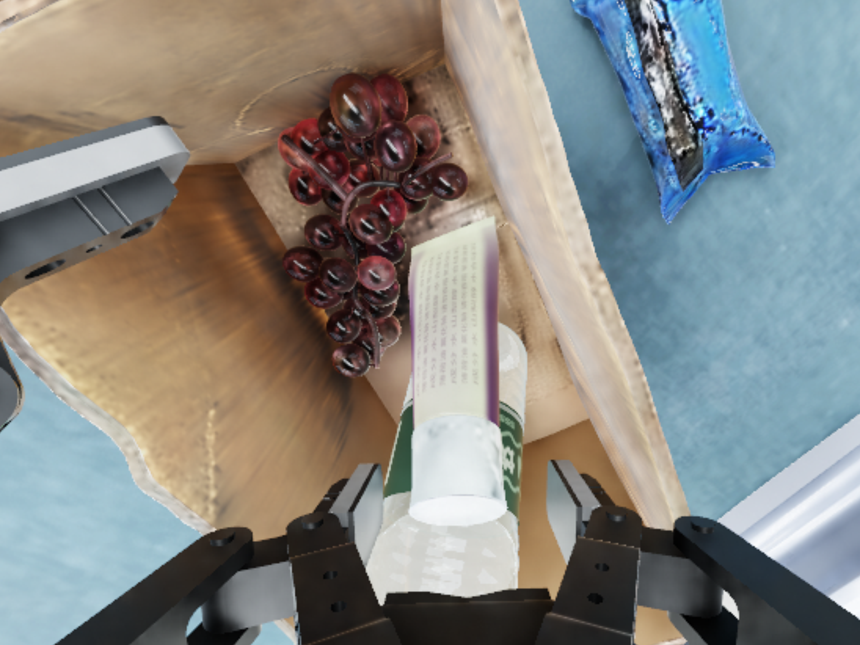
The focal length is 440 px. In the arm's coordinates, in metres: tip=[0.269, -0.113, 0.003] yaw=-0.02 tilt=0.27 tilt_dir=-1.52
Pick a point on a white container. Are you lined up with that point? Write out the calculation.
White container: at (443, 269)
Going straight down, the gripper lands at: (463, 442)
Gap right in the image ≈ -0.007 m
Gap up in the image ≈ 0.055 m
Image right, in the arm's axes = (cos(yaw), sin(yaw)) = (cos(-0.02), sin(-0.02)) = (1.000, -0.020)
Image up, in the arm's axes = (-sin(yaw), cos(yaw)) = (0.020, 1.000)
Move = gap right · image right + gap up · image up = -0.007 · (1.000, -0.020) + 0.055 · (0.020, 1.000) = (-0.006, 0.055) m
New position = tip + move = (0.269, -0.113) + (-0.006, 0.055) = (0.263, -0.058) m
Length of the move = √((-0.006)² + 0.055²) = 0.055 m
Lined up (within 0.02 m)? 0.055 ≥ 0.02, so no
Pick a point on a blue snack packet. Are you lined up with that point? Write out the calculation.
Blue snack packet: at (678, 57)
Going straight down, the gripper lands at: (463, 442)
Gap right in the image ≈ 0.098 m
Gap up in the image ≈ 0.143 m
Image right, in the arm's axes = (cos(yaw), sin(yaw)) = (cos(-0.02), sin(-0.02)) = (1.000, -0.020)
Image up, in the arm's axes = (-sin(yaw), cos(yaw)) = (0.020, 1.000)
Move = gap right · image right + gap up · image up = 0.098 · (1.000, -0.020) + 0.143 · (0.020, 1.000) = (0.101, 0.141) m
New position = tip + move = (0.269, -0.113) + (0.101, 0.141) = (0.370, 0.028) m
Length of the move = √(0.101² + 0.141²) = 0.173 m
Lined up (within 0.02 m)? 0.173 ≥ 0.02, so no
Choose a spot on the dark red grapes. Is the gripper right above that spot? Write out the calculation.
Dark red grapes: at (341, 181)
Going straight down, the gripper lands at: (463, 442)
Gap right in the image ≈ -0.053 m
Gap up in the image ≈ 0.094 m
Image right, in the arm's axes = (cos(yaw), sin(yaw)) = (cos(-0.02), sin(-0.02)) = (1.000, -0.020)
Image up, in the arm's axes = (-sin(yaw), cos(yaw)) = (0.020, 1.000)
Move = gap right · image right + gap up · image up = -0.053 · (1.000, -0.020) + 0.094 · (0.020, 1.000) = (-0.051, 0.095) m
New position = tip + move = (0.269, -0.113) + (-0.051, 0.095) = (0.218, -0.018) m
Length of the move = √((-0.051)² + 0.095²) = 0.108 m
Lined up (within 0.02 m)? 0.108 ≥ 0.02, so no
